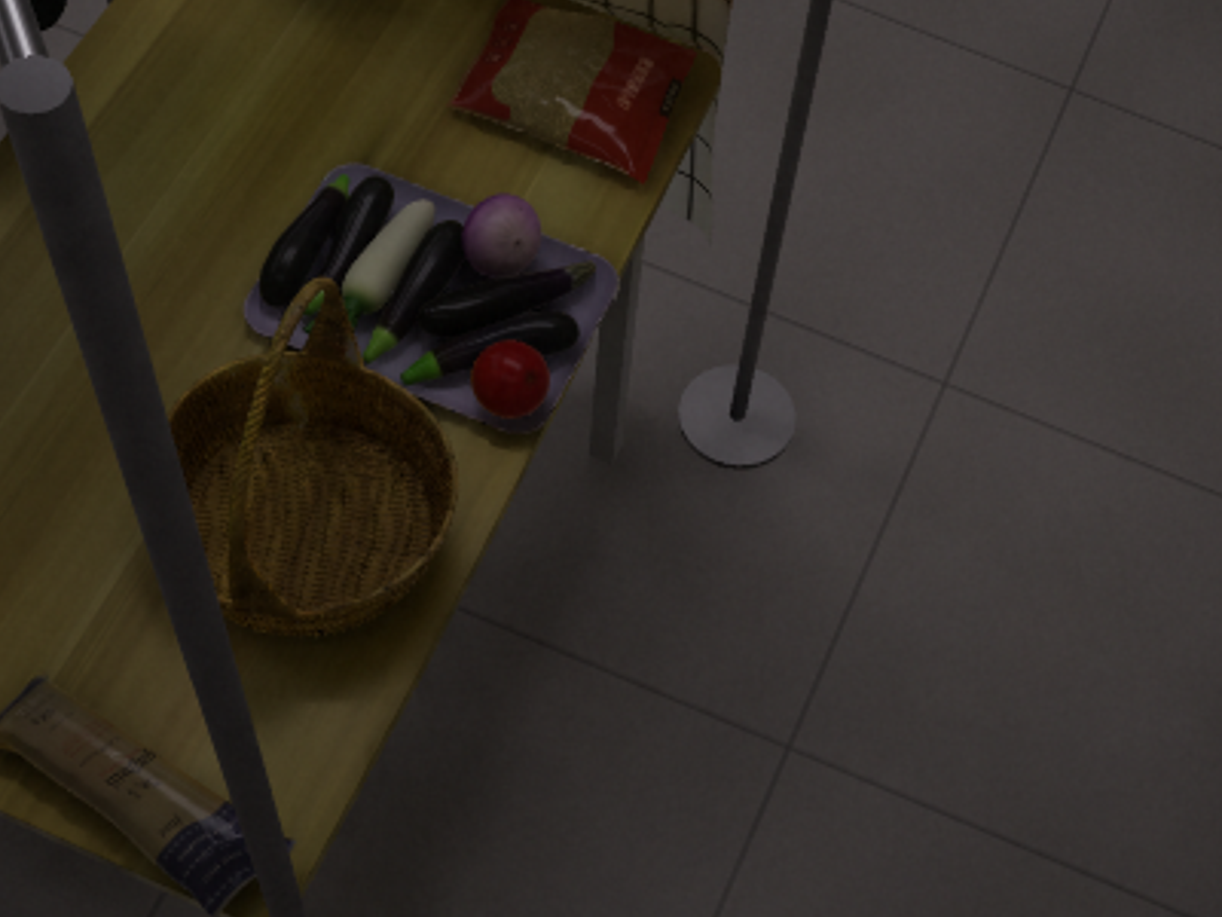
### The purple onion at 493,249 and the long food package at 47,732: which is further from the camera?
The purple onion

### How wide is the red pasta bag at 575,99, so I know how far to open the claw? No need to be exact. Spell it out.
Twenty centimetres

### What's the as-the-crow-flies distance from the red pasta bag at 575,99 to the wicker basket at 374,484? No need to be exact. Spell it out.
Forty-six centimetres

